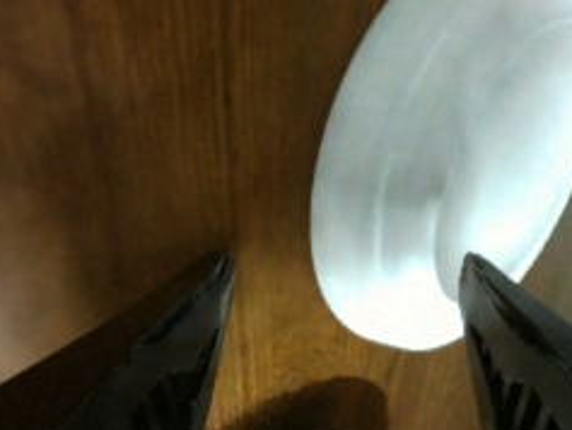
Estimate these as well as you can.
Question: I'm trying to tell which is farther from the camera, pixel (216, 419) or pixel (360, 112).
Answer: pixel (216, 419)

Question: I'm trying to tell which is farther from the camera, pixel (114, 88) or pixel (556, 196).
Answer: pixel (556, 196)

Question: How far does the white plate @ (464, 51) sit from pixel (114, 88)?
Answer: It's about 8.3 cm.

